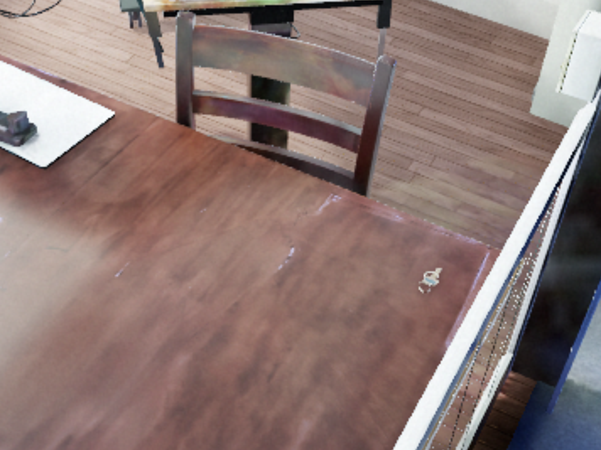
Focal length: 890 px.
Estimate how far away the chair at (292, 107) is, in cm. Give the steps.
Actual size ≈ 42.0 cm
Edges: (175, 81), (382, 128)
Size in pixels = √((382 - 175)² + (128 - 81)²) = 212 px
Distance from the camera = focal length × actual size / size in pixels = 890 × 42.0 / 212 = 176.3 cm
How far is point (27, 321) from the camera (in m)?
1.409
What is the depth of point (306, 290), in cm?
150.5
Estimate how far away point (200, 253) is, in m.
1.539
